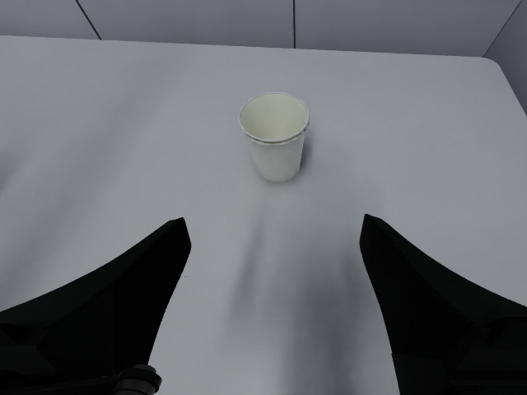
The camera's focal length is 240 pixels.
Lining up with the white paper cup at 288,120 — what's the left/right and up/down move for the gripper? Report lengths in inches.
0.3 right, 0.4 up
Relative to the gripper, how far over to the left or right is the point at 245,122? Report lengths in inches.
1.6 left
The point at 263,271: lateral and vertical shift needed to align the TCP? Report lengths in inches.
0.7 left, 4.6 down
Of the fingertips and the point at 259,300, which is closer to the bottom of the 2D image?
the point at 259,300
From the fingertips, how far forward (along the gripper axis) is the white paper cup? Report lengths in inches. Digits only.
7.7
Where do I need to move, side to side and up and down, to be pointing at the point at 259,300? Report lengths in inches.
0.8 left, 5.1 down
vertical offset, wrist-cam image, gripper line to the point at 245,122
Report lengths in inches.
0.6 up
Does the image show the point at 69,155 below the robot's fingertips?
no
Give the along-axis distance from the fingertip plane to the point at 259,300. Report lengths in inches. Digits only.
2.2
